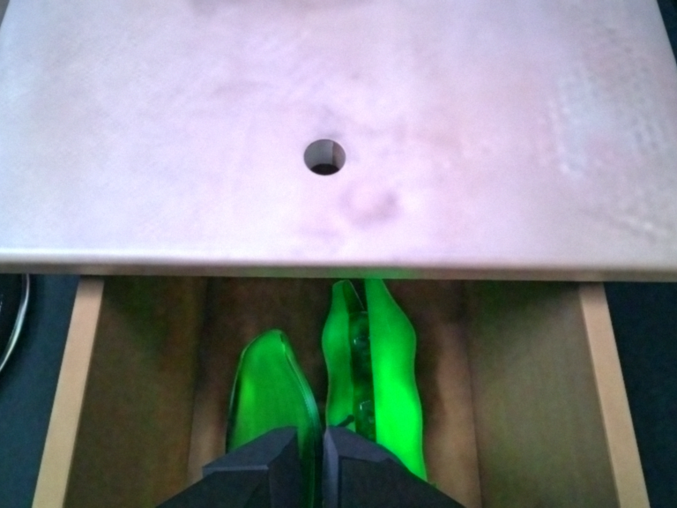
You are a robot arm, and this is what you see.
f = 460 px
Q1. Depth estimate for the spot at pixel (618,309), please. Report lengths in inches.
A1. 7.7 inches

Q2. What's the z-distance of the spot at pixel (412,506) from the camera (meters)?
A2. 0.061 meters

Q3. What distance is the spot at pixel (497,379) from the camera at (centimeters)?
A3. 14.1 centimeters

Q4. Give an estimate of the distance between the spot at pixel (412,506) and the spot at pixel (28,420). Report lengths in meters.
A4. 0.173 meters

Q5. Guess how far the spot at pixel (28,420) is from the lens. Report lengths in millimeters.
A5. 173 millimeters

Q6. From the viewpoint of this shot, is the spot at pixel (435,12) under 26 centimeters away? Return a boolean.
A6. True

